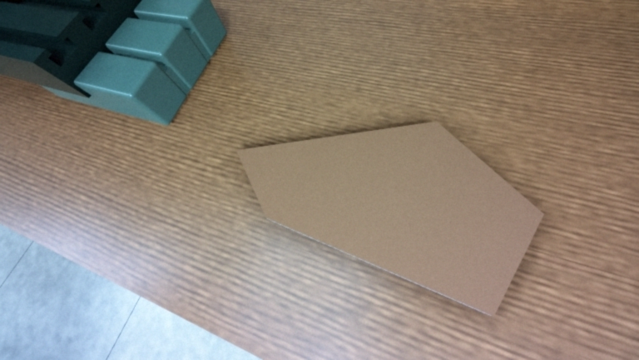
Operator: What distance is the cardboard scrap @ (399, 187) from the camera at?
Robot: 7.6 cm
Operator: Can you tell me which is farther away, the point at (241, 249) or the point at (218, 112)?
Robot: the point at (218, 112)
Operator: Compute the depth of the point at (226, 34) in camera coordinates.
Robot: 12.4 cm
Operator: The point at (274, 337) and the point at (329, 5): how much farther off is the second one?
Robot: 5.1 cm
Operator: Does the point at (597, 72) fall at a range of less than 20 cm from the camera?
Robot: yes
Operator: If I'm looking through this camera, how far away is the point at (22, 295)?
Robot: 87.2 cm
